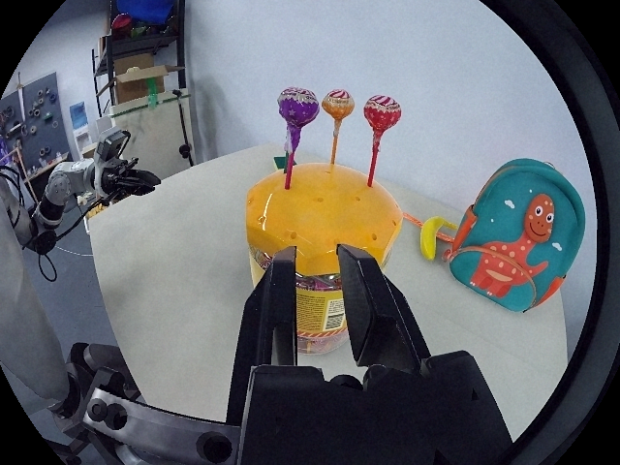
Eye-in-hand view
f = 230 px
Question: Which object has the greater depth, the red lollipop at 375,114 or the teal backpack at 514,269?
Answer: the teal backpack

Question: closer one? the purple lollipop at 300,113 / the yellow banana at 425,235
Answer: the purple lollipop

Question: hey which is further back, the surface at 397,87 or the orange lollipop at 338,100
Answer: the surface at 397,87

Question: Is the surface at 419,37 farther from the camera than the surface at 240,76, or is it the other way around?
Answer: the surface at 240,76

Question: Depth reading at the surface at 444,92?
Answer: about 479 mm

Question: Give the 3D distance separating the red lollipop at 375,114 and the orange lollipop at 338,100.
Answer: about 40 mm

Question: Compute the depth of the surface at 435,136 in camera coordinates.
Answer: about 561 mm

